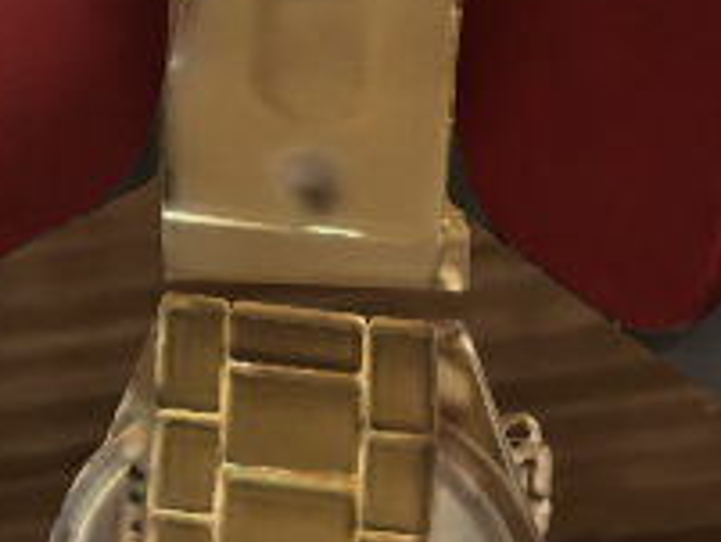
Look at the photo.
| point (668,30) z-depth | 11.2 cm |
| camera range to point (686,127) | 11.1 cm |
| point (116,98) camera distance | 12.9 cm |
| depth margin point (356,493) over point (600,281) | 3.7 cm |
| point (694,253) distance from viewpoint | 11.1 cm |
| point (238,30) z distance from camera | 12.8 cm |
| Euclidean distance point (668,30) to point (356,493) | 5.8 cm |
